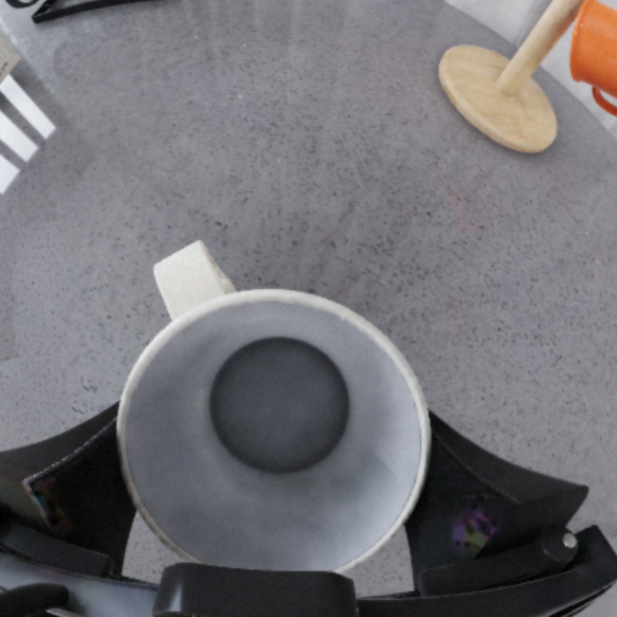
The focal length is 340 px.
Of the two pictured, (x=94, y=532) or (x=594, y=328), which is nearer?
(x=94, y=532)

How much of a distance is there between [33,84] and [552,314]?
0.534m

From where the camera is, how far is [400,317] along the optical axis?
0.690 feet

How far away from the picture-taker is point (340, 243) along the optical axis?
8.44 inches

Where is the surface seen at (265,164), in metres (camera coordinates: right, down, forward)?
(-0.029, -0.099, 0.219)

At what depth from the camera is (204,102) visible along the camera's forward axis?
0.225 meters

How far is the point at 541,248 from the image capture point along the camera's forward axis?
8.99 inches

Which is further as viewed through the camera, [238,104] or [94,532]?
[238,104]

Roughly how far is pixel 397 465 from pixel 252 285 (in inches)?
5.62

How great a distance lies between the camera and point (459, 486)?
63 millimetres

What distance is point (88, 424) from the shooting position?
0.237 feet

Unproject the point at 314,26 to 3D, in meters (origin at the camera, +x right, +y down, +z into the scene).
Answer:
(0.010, -0.266, 0.248)

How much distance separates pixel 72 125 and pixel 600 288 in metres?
0.484

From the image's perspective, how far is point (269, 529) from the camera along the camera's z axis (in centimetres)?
10.1

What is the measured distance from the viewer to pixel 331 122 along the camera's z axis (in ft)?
0.751

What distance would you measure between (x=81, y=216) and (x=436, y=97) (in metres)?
0.302

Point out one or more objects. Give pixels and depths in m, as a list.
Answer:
- wooden mug tree (496,101): 0.234 m
- orange mug (586,61): 0.133 m
- cream cup (322,432): 0.167 m

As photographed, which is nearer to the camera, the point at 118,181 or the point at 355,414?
the point at 355,414
